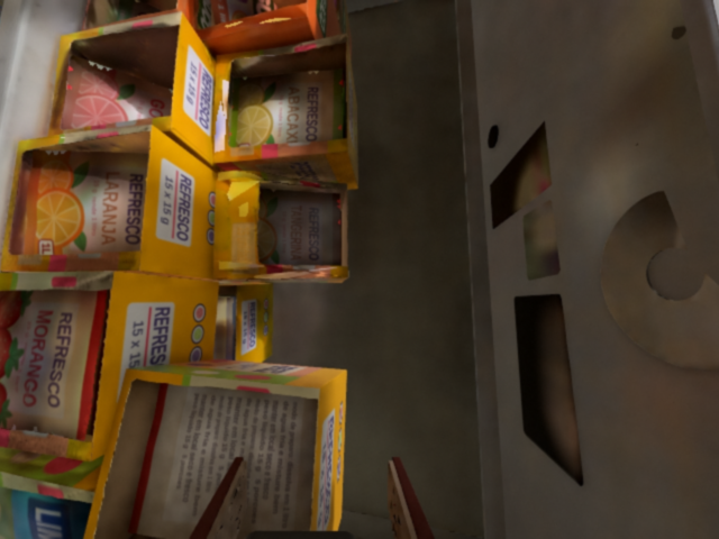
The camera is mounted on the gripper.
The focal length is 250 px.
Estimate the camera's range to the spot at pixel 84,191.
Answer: Depth: 160 mm.
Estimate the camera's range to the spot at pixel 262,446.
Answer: Depth: 140 mm.
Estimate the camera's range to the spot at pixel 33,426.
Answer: Depth: 119 mm.
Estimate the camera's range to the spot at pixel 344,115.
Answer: Depth: 230 mm.
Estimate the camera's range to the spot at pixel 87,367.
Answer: Depth: 119 mm.
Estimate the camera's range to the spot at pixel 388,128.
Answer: Depth: 449 mm.
